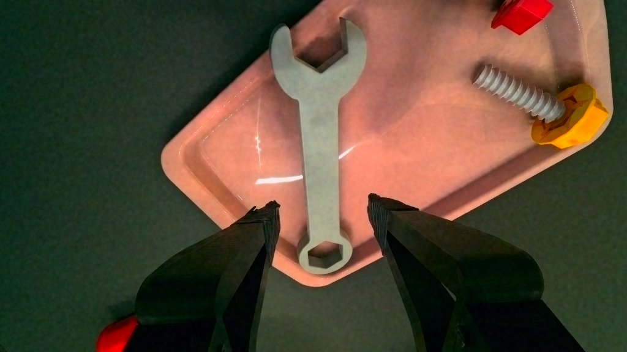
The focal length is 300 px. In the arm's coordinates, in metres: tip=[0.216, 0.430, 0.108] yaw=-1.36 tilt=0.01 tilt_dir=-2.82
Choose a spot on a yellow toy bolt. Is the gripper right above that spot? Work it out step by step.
Yellow toy bolt: pixel (572, 106)
Going straight down, the gripper lands at: (321, 180)
Offset right in the picture ≈ 0.124 m
Offset up in the picture ≈ 0.038 m
Picture right, in the arm's axes = (cos(yaw), sin(yaw)) = (cos(-1.36), sin(-1.36)) = (0.209, -0.978)
Picture up, in the arm's axes = (-sin(yaw), cos(yaw)) = (0.978, 0.209)
Move = offset right × picture right + offset up × picture up = 0.124 × (0.209, -0.978) + 0.038 × (0.978, 0.209) = (0.063, -0.113) m
New position = tip + move = (0.216, 0.430) + (0.063, -0.113) = (0.279, 0.317) m
Length of the move = √(0.063² + (-0.113)²) = 0.129 m
Lined up (within 0.02 m)? 0.129 ≥ 0.02, so no
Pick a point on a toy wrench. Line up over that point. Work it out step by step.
Toy wrench: pixel (316, 154)
Going straight down, the gripper lands at: (321, 180)
Offset right in the picture ≈ -0.002 m
Offset up in the picture ≈ 0.017 m
Picture right, in the arm's axes = (cos(yaw), sin(yaw)) = (cos(-1.36), sin(-1.36)) = (0.209, -0.978)
Picture up, in the arm's axes = (-sin(yaw), cos(yaw)) = (0.978, 0.209)
Move = offset right × picture right + offset up × picture up = -0.002 × (0.209, -0.978) + 0.017 × (0.978, 0.209) = (0.016, 0.006) m
New position = tip + move = (0.216, 0.430) + (0.016, 0.006) = (0.232, 0.436) m
Length of the move = √(0.016² + 0.006²) = 0.017 m
Lined up before the move (within 0.02 m)? 0.017 < 0.02, so yes
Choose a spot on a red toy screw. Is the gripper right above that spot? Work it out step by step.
Red toy screw: pixel (508, 12)
Going straight down, the gripper lands at: (321, 180)
Offset right in the picture ≈ 0.076 m
Offset up in the picture ≈ 0.081 m
Picture right, in the arm's axes = (cos(yaw), sin(yaw)) = (cos(-1.36), sin(-1.36)) = (0.209, -0.978)
Picture up, in the arm's axes = (-sin(yaw), cos(yaw)) = (0.978, 0.209)
Move = offset right × picture right + offset up × picture up = 0.076 × (0.209, -0.978) + 0.081 × (0.978, 0.209) = (0.095, -0.057) m
New position = tip + move = (0.216, 0.430) + (0.095, -0.057) = (0.311, 0.373) m
Length of the move = √(0.095² + (-0.057)²) = 0.111 m
Lined up (within 0.02 m)? 0.111 ≥ 0.02, so no
